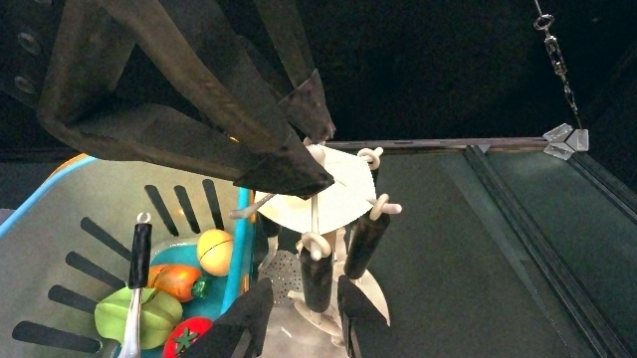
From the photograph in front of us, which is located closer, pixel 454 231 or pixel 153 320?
pixel 153 320

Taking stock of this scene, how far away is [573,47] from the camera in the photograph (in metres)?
0.35

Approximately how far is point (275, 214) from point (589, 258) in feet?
1.33

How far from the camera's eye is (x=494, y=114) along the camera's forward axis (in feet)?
1.38

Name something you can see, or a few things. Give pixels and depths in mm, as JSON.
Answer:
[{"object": "kitchen utensil", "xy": [319, 317], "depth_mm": 157}, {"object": "orange toy carrot", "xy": [172, 278], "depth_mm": 250}]

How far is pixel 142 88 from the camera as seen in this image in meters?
0.38

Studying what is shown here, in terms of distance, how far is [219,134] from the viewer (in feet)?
0.27

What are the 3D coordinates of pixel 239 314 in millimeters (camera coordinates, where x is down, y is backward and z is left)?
(51, -94, 30)

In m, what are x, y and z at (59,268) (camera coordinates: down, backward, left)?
(0.076, -0.215, 0.221)

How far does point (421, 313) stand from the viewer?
0.856 feet

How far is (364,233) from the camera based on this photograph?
0.12 metres

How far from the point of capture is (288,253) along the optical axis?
24.8 cm

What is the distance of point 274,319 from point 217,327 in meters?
0.18

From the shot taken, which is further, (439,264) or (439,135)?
(439,135)

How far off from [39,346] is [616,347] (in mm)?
475

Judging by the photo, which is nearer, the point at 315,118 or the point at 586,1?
the point at 315,118

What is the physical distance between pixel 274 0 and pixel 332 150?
0.07m

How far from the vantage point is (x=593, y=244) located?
1.042 feet
